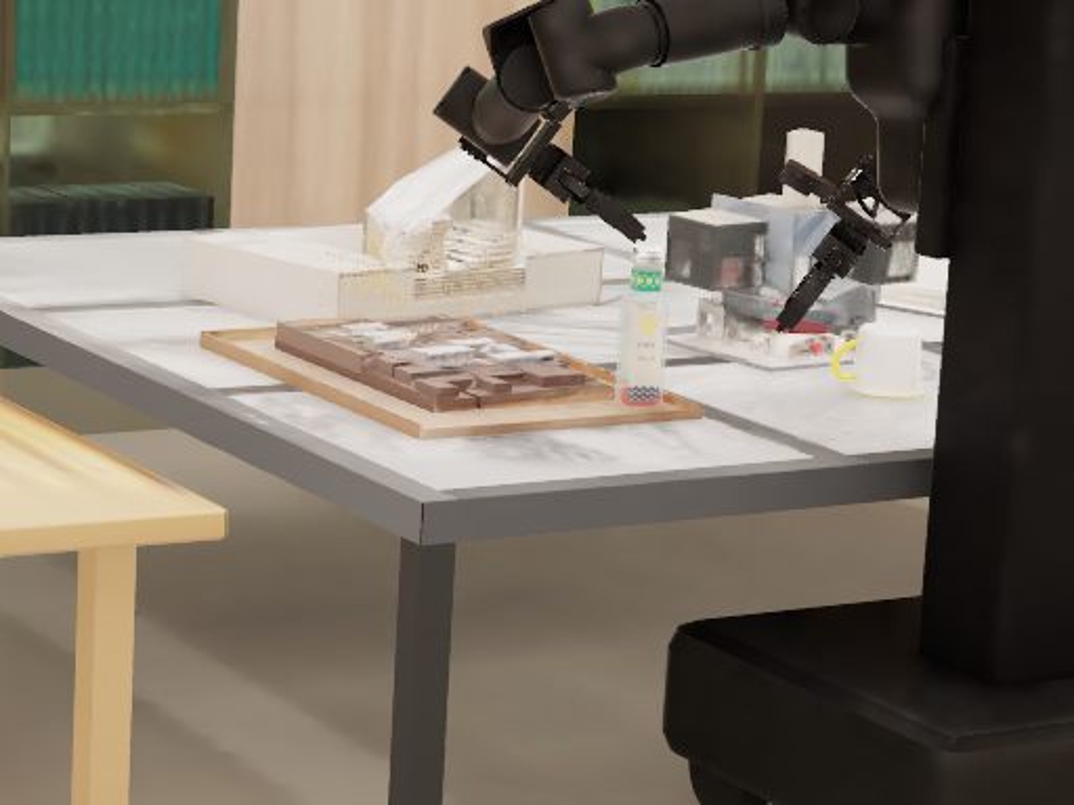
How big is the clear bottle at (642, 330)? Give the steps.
Physical span ≈ 18.5 cm
Edge pixels: (639, 406), (646, 264)
Apparent span = √((646 - 639)² + (406 - 264)²) = 142 px
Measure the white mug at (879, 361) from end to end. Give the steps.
Physical span ≈ 11.9 cm
Edge pixels: (833, 361), (920, 361)
Apparent span = 920 - 833 = 87 px
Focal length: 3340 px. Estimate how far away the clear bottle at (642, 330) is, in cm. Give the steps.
Depth = focal length × physical span / apparent span = 3340 × 18.5 / 142 = 435.1 cm
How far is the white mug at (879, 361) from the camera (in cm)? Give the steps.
Depth = focal length × physical span / apparent span = 3340 × 11.9 / 87 = 456.9 cm
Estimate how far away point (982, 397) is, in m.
4.01
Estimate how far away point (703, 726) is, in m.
4.18
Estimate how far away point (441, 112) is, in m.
4.13
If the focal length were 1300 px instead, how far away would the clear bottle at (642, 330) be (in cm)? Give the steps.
Depth = focal length × physical span / apparent span = 1300 × 18.5 / 142 = 169.4 cm
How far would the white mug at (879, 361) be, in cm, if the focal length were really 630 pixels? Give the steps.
Depth = focal length × physical span / apparent span = 630 × 11.9 / 87 = 86.2 cm
